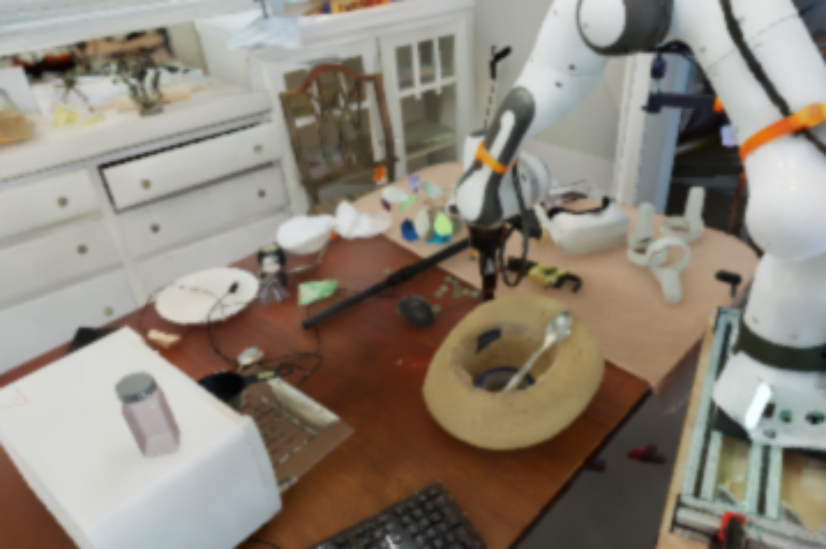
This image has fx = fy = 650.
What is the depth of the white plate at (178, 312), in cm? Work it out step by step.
Physical span: about 21.6 cm
Edges: (157, 306), (258, 286)
Span in the image = sqrt((258 - 157)^2 + (306 - 286)^2) = 103 px
Distance from the camera = focal length * physical span / span in the image = 650 * 21.6 / 103 = 136.3 cm
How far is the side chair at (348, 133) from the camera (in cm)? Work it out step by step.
Physical span: about 44.6 cm
Edges: (291, 147), (392, 123)
Span in the image = sqrt((392 - 291)^2 + (147 - 123)^2) = 104 px
Distance from the camera = focal length * physical span / span in the image = 650 * 44.6 / 104 = 278.8 cm
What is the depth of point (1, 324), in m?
2.241
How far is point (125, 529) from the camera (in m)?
0.750
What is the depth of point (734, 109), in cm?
75.7
